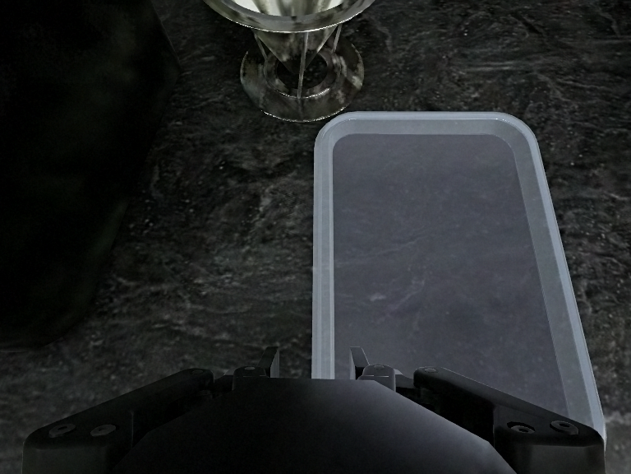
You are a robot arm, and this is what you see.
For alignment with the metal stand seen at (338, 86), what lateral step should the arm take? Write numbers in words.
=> nineteen millimetres to the right
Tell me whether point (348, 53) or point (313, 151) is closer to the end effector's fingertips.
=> point (313, 151)
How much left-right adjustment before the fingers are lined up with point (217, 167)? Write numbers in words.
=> sixty-nine millimetres to the left
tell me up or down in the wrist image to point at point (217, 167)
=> up
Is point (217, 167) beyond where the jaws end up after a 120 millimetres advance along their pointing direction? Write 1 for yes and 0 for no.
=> 0
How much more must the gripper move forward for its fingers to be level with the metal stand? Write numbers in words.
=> seventy-one millimetres
